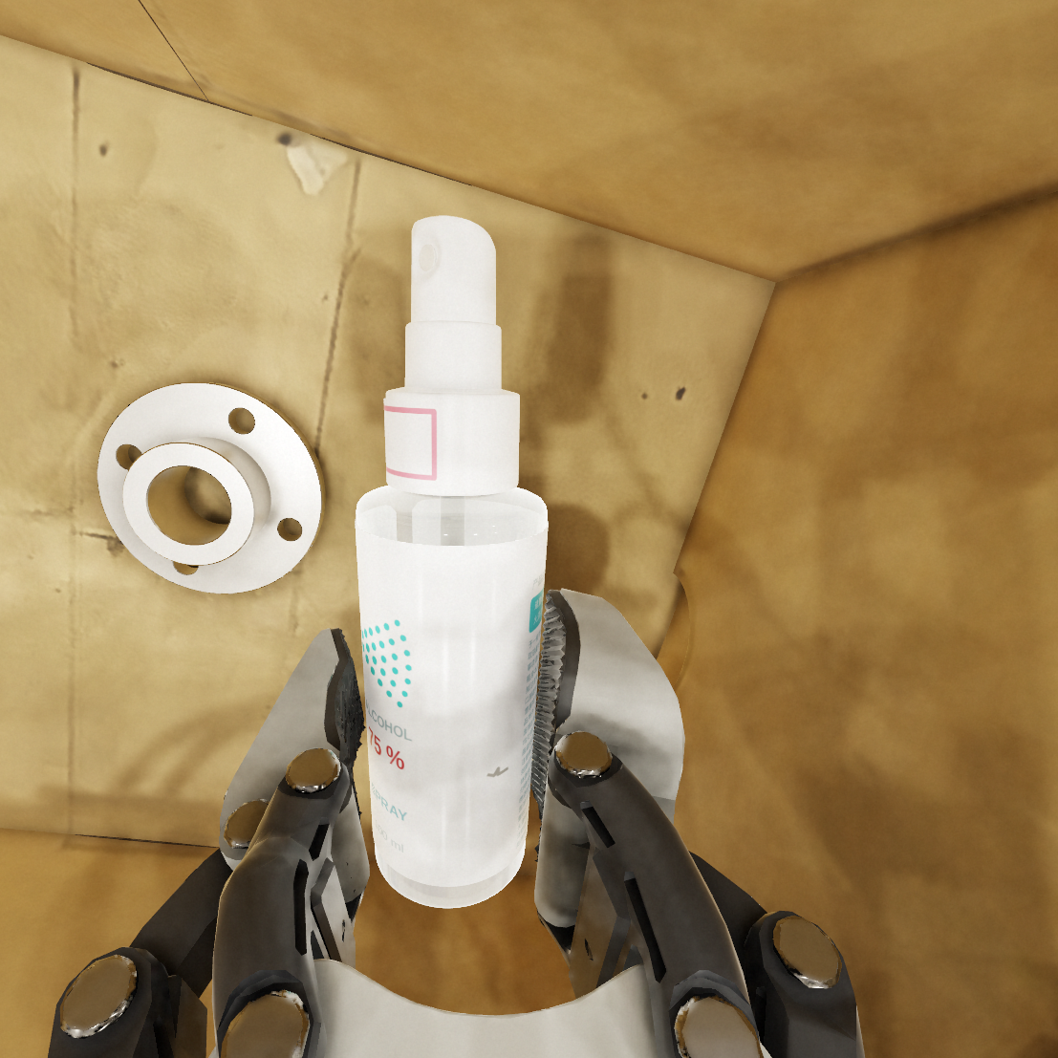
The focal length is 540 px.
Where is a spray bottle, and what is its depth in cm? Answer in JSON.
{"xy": [462, 847], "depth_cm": 11.7}
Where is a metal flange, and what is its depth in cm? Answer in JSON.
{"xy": [204, 416], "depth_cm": 13.7}
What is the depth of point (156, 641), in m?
0.161
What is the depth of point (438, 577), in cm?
9.6
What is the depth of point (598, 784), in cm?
7.2
